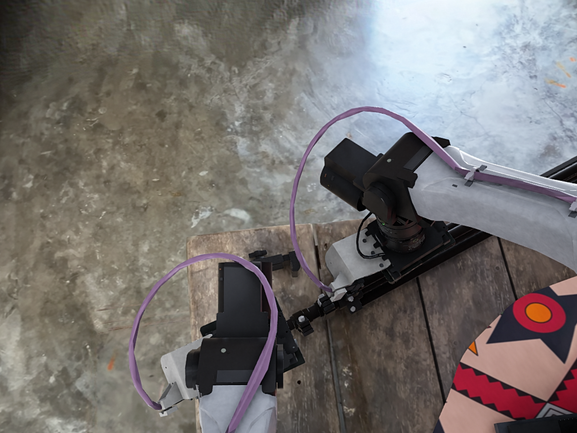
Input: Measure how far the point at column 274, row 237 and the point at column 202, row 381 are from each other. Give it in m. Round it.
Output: About 0.44m apart.
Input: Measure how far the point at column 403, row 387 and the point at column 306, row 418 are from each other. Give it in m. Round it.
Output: About 0.14m apart.
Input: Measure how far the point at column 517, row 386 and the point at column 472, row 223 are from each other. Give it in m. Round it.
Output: About 0.38m apart.
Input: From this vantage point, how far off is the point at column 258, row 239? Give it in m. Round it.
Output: Somewhere near 0.89m.
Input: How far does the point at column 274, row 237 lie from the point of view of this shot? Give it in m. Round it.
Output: The point at column 274, row 237 sits about 0.89m away.
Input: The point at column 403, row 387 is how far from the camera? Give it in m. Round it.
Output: 0.80m, roughly.
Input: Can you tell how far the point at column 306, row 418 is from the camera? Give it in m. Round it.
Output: Estimated at 0.78m.
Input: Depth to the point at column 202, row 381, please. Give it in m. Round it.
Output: Approximately 0.47m.
